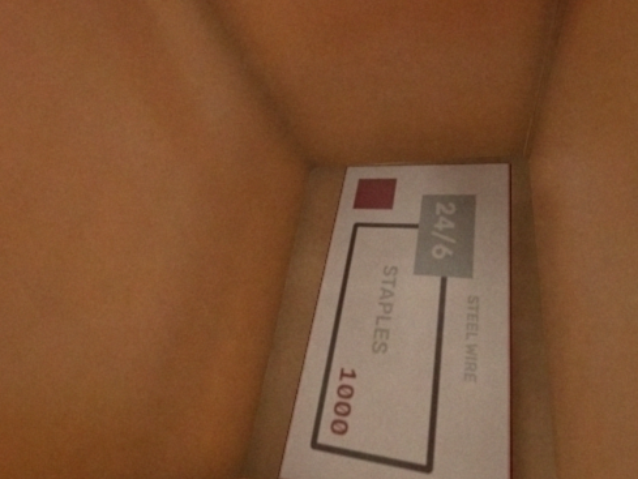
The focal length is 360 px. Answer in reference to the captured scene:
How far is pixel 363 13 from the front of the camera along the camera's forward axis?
0.211ft

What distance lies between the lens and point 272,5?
0.067m

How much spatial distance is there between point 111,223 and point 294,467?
47mm

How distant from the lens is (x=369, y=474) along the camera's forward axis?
5.6 cm

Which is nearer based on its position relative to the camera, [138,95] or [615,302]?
[615,302]

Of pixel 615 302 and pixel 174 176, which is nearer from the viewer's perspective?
pixel 615 302

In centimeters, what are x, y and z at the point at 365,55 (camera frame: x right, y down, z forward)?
(1.0, -3.6, 7.2)

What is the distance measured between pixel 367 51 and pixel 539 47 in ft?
0.105

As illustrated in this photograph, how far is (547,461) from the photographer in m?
0.057

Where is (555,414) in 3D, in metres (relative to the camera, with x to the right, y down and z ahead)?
(0.043, 0.031, 0.057)

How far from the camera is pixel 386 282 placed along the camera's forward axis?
0.227 feet

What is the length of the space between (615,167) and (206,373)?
0.069 meters

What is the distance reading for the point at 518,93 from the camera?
7.0 cm

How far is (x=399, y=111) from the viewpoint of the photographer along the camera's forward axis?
0.082 meters

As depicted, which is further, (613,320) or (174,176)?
(174,176)

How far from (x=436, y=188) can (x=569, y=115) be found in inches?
1.13

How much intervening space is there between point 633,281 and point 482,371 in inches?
1.26

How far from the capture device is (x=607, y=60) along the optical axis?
3.6cm

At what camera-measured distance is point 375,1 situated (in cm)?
6.2

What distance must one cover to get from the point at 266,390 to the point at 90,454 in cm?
3.9

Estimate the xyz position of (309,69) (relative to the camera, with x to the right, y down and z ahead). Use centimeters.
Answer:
(-0.1, -3.6, 7.8)
